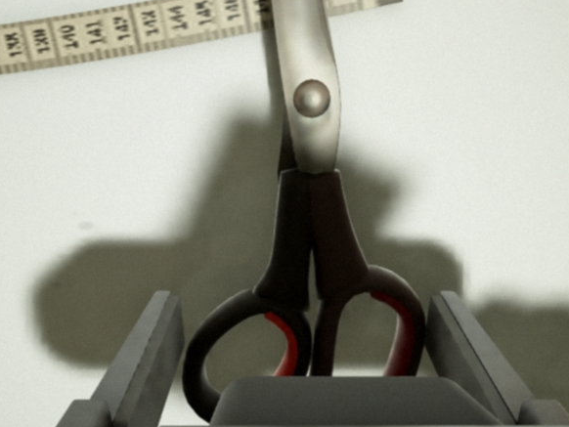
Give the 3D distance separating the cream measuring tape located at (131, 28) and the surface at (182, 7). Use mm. 20 mm
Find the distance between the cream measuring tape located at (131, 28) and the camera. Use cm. 16.5 cm
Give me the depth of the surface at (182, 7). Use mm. 164 mm
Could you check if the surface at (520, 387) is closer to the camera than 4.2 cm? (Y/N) N
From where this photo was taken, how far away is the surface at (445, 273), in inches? 7.6 in
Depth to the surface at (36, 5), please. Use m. 0.166 m
